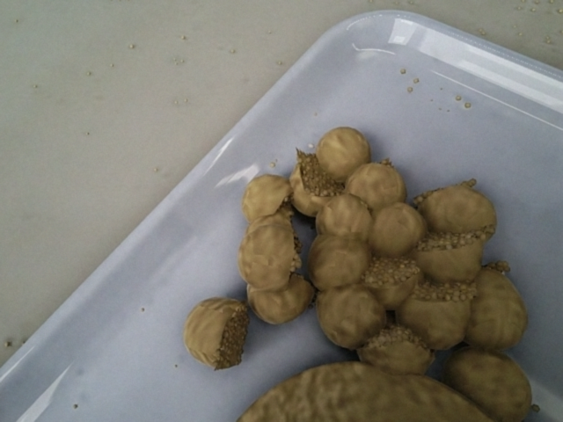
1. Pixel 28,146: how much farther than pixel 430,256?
6.8 centimetres
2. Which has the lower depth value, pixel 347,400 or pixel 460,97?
Pixel 347,400
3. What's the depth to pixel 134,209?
14.3 centimetres
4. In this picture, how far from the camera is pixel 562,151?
12.1 centimetres
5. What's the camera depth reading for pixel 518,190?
11.8 centimetres
